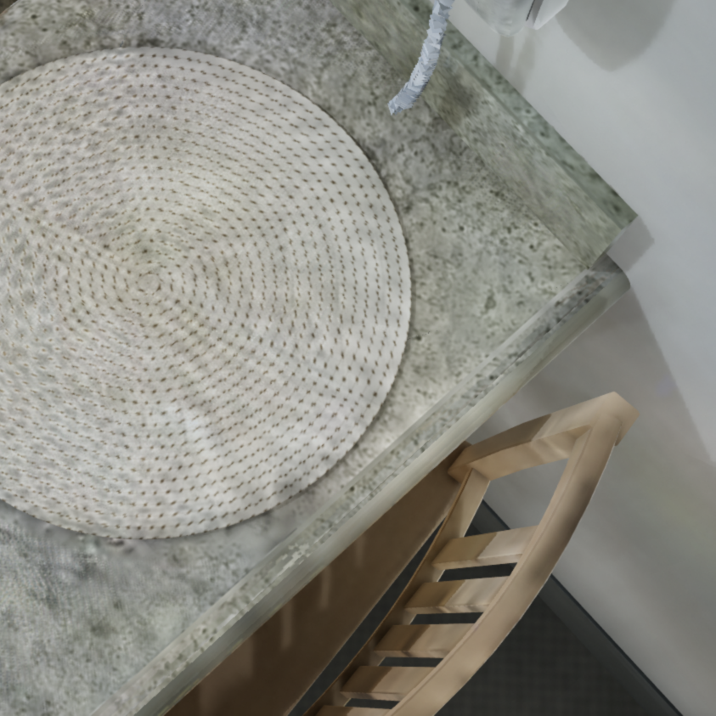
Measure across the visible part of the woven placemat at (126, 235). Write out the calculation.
Actual span ≈ 39.7 cm
Edge pixels: (67, 57), (224, 527)
Span in pixels = √((224 - 67)² + (527 - 57)²) = 496 px
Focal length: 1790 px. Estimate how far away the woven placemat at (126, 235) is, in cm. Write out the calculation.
Distance from the camera = focal length × actual span / span in pixels = 1790 × 39.7 / 496 = 143.3 cm
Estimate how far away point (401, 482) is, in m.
1.370
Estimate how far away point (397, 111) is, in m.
1.415
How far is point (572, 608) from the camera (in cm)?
223.3
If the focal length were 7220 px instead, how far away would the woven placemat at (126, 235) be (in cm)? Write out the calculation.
Distance from the camera = focal length × actual span / span in pixels = 7220 × 39.7 / 496 = 577.9 cm
